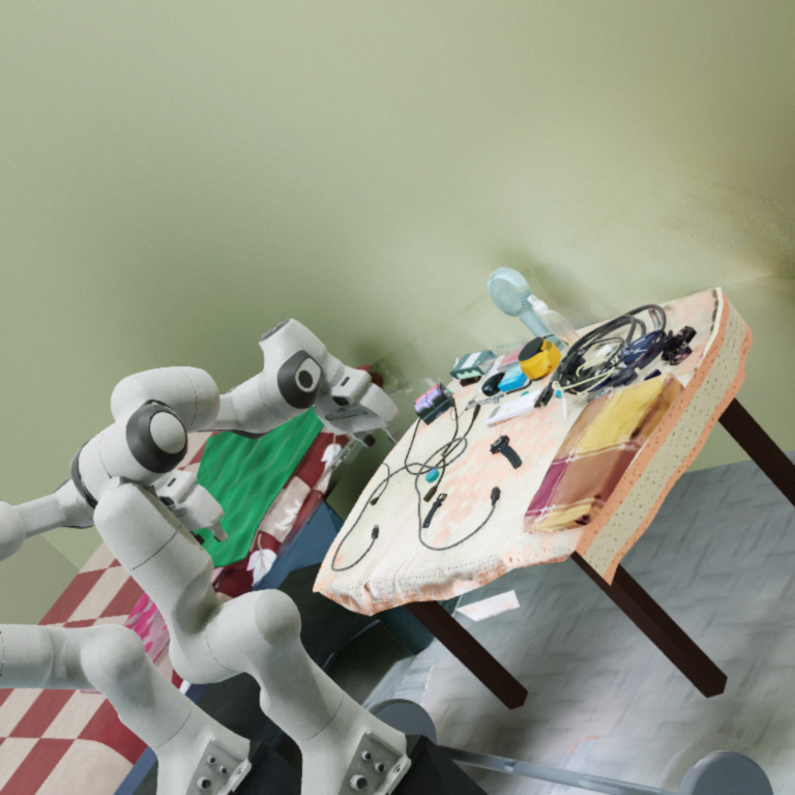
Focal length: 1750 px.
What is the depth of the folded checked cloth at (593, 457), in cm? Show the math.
True span ≈ 33.9 cm
Endpoints: (541, 532), (647, 380)
Span in the image = √((647 - 541)² + (532 - 380)²) = 185 px
Distance = focal length × true span / span in the image = 1750 × 33.9 / 185 = 320.7 cm
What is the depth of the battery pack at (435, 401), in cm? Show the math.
True span ≈ 8.9 cm
Endpoints: (418, 415), (450, 390)
Span in the image = √((450 - 418)² + (415 - 390)²) = 41 px
Distance = focal length × true span / span in the image = 1750 × 8.9 / 41 = 379.9 cm
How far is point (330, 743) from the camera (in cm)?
274.0
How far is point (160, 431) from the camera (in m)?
2.634
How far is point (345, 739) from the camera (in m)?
2.745
